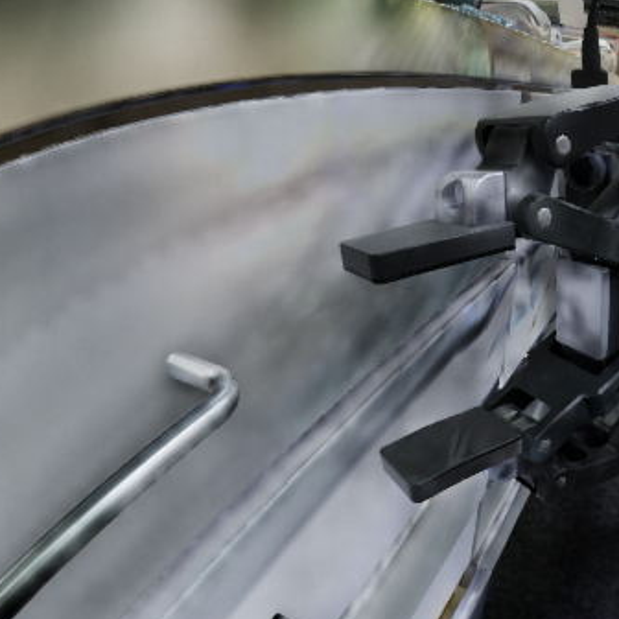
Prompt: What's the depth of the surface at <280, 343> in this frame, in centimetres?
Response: 20

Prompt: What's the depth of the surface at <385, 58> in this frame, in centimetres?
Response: 20

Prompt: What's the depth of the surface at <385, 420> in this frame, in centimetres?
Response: 27

